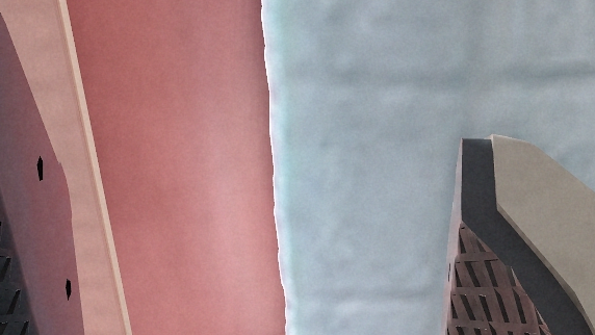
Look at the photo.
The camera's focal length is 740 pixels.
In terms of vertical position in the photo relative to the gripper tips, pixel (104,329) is further down.
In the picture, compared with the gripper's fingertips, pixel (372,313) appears lower.
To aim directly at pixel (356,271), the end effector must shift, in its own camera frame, down.
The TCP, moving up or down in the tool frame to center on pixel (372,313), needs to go 3.1 cm down.
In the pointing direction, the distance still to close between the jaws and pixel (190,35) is 1.8 cm.
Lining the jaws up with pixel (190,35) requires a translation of 0.9 cm to the left and 0.8 cm up.
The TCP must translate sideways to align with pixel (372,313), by 1.2 cm to the right.
